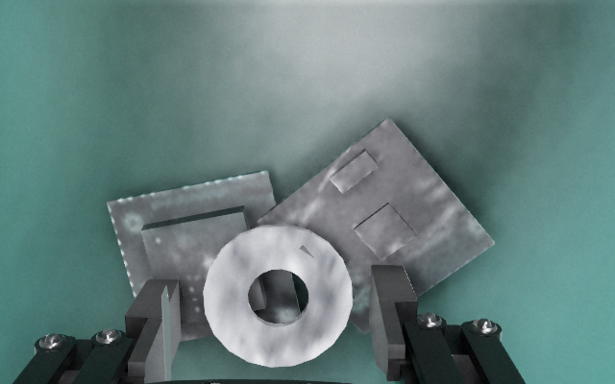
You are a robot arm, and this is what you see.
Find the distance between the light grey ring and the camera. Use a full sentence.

Measured from the camera, the light grey ring is 6.5 in away.

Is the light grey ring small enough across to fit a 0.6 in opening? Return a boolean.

False

